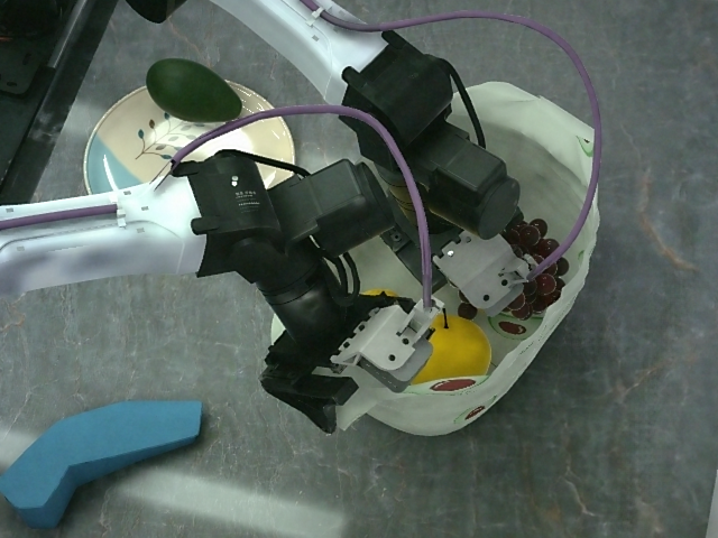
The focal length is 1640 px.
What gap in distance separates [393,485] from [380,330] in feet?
0.88

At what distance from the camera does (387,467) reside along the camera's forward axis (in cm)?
147.8

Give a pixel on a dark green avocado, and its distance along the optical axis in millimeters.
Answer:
[213,100], 1626 millimeters

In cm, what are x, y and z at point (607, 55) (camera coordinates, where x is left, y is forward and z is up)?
(-26.1, 172.1, 22.5)

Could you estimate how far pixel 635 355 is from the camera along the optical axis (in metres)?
1.54

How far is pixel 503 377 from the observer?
1.41 meters

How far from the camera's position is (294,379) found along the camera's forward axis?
1.32 m

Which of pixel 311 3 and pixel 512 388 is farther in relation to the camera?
pixel 512 388

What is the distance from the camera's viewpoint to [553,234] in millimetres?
1562

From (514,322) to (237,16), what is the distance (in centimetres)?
40.8

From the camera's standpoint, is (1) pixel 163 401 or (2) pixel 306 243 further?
(1) pixel 163 401

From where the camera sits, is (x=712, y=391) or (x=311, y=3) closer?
(x=311, y=3)

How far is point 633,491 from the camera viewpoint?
1469mm

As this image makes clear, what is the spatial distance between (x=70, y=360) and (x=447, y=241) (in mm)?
375

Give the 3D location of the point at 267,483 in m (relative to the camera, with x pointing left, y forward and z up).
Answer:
(0.082, 1.469, -0.193)

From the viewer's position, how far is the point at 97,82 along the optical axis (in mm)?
1694

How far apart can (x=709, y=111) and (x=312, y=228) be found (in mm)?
616

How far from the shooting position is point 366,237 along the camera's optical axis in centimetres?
126.4
